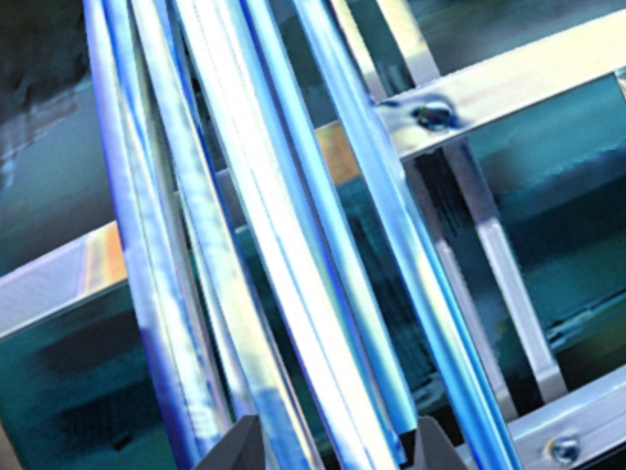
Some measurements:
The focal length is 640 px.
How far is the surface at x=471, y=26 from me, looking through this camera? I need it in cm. 29.4 cm
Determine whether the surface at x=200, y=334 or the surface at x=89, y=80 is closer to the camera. the surface at x=200, y=334
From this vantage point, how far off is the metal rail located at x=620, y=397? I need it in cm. 21.4 cm
